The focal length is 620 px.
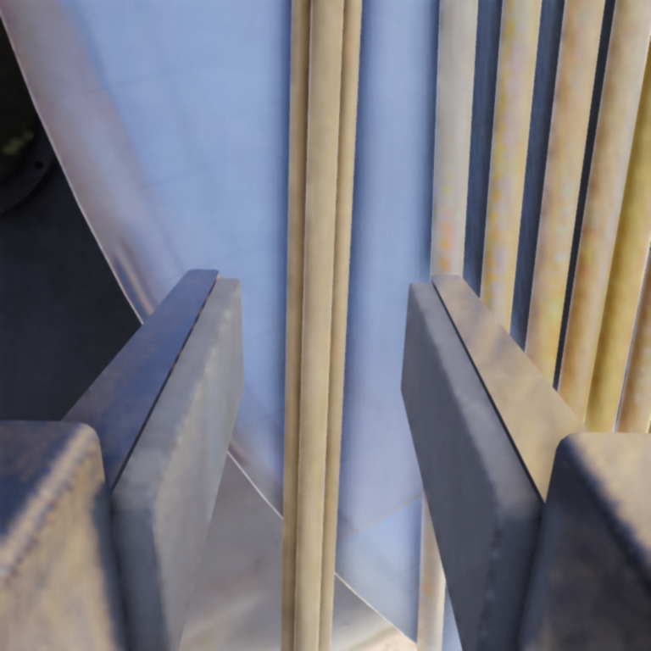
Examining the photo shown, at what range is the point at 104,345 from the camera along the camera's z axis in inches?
20.82

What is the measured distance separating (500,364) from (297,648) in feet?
0.688

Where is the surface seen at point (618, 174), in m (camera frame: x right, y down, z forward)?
(0.080, -0.041, 0.169)

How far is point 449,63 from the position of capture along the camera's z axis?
15.9 centimetres

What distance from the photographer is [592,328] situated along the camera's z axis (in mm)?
186

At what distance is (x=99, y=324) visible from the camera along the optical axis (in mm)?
521

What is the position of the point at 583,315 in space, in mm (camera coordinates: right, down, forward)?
(77, -3, 185)

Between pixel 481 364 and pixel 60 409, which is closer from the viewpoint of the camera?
pixel 481 364

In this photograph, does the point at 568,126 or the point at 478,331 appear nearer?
the point at 478,331

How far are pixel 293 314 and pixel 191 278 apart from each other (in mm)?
104

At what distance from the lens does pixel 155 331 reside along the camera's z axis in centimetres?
6.6

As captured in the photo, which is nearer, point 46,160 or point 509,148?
point 509,148

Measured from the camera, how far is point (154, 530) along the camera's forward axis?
43 millimetres

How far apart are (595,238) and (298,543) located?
5.43 inches

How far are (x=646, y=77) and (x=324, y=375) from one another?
0.120 m

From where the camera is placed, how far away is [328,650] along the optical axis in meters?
0.242

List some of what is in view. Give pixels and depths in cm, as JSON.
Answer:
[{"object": "tan stick", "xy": [588, 275], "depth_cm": 18.0}]

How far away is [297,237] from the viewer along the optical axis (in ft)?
0.582
